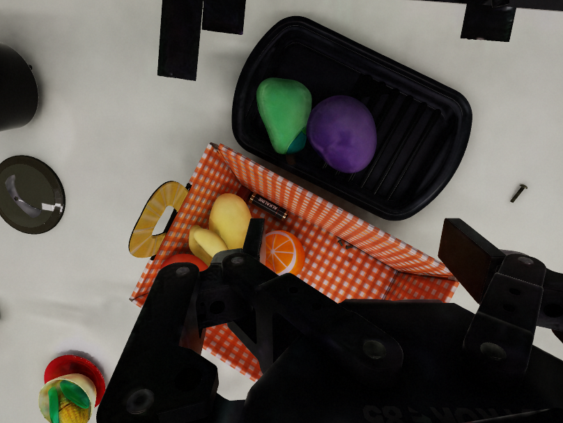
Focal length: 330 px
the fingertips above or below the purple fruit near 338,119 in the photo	below
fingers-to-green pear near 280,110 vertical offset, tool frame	up: 0.040 metres
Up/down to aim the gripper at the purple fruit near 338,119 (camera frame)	up
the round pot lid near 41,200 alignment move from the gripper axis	left: 0.362 metres, down: 0.085 metres
